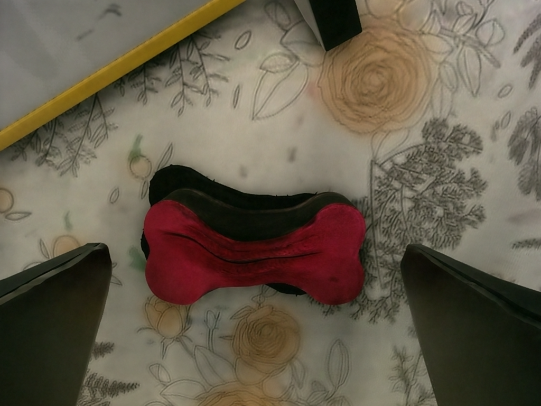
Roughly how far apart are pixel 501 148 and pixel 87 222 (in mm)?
153

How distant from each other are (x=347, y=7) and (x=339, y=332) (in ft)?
0.390

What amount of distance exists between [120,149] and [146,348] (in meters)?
0.078

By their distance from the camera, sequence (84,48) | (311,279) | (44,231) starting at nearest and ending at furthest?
(84,48)
(311,279)
(44,231)

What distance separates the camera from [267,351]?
0.194m

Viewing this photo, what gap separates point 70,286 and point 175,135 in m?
0.072

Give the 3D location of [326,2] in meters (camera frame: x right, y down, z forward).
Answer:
(0.016, -0.056, 0.138)

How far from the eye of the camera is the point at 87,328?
0.428 feet

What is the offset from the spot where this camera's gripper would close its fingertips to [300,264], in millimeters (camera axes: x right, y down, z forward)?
(14, 10, 16)

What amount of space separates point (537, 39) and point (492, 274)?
3.40 inches

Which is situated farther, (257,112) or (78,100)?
(257,112)

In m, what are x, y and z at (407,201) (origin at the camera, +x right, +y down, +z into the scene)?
(0.051, -0.001, 0.182)

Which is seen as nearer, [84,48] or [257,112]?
[84,48]

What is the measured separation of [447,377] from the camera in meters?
0.120

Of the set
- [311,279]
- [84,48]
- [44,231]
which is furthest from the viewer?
[44,231]

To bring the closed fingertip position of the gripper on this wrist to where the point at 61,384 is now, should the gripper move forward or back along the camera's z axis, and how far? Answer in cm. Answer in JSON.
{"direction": "back", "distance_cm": 2.7}

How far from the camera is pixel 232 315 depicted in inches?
7.49

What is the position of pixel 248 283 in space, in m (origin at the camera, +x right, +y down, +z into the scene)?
(-0.007, 0.026, 0.157)

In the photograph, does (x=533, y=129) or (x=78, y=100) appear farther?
(x=533, y=129)

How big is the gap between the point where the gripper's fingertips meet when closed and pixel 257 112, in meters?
0.052

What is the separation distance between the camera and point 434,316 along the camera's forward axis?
12.7 cm

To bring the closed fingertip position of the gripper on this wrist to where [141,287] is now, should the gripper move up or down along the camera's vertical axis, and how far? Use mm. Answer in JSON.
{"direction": "down", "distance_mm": 22}

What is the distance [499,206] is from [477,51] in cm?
5.7

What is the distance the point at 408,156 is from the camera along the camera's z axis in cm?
17.8

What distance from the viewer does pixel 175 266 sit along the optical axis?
163mm

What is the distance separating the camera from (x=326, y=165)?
0.584 ft

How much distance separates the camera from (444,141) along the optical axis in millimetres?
177
